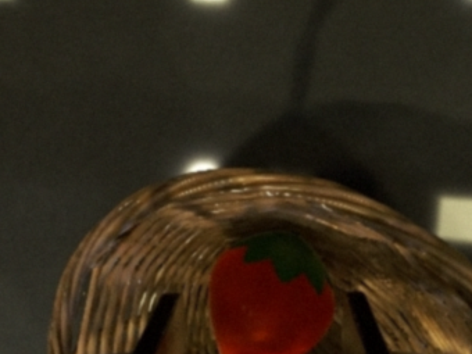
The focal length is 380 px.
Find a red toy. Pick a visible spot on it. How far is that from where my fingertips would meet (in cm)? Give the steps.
Where the fingertips would meet: at (263, 310), depth ≈ 13.4 cm
Red toy: at (283, 322), depth ≈ 11.5 cm
Forward = object depth - fingertip depth = 11.5 - 13.4 = -1.9 cm
Right of the fingertips ≈ 0.6 cm
Down from the fingertips ≈ -0.4 cm
Total distance = √(forward² + right² + down²) = √((-1.9)² + 0.6² + (-0.4)²) = 2.0 cm
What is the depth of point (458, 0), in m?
0.131
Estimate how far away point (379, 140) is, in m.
0.145
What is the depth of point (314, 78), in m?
0.146
